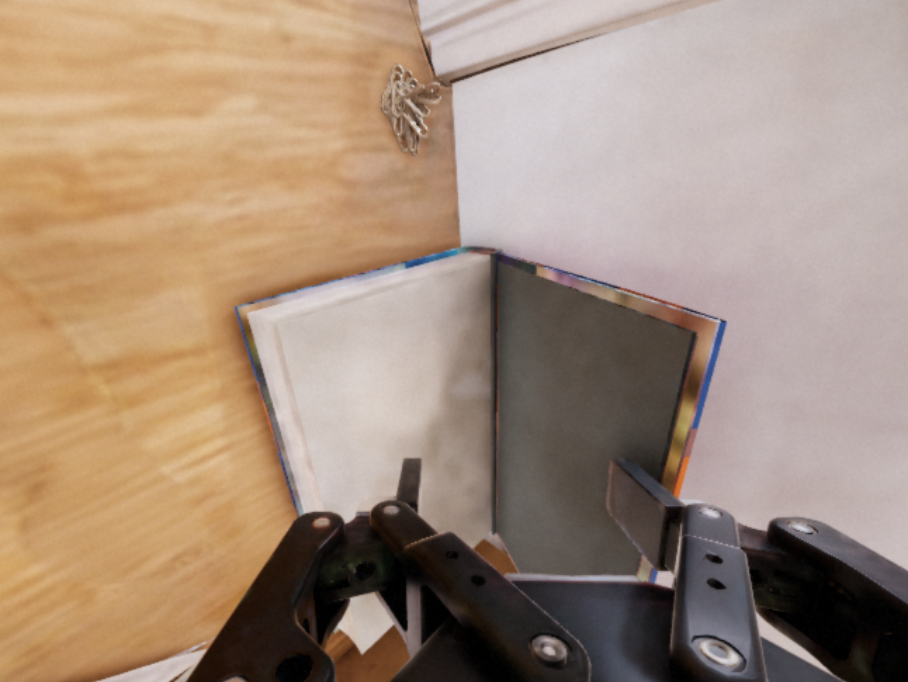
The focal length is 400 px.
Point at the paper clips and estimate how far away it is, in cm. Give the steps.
Pixel: (402, 111)
Edges: (382, 101), (425, 118)
Size in pixels = sqrt((425 - 382)**2 + (118 - 101)**2) = 46 px
Actual size ~ 2.3 cm
Distance = focal length * actual size / size in pixels = 400 * 2.3 / 46 = 20.0 cm
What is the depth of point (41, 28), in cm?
12.2
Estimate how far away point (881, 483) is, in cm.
16.6
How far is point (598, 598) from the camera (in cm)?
8.2
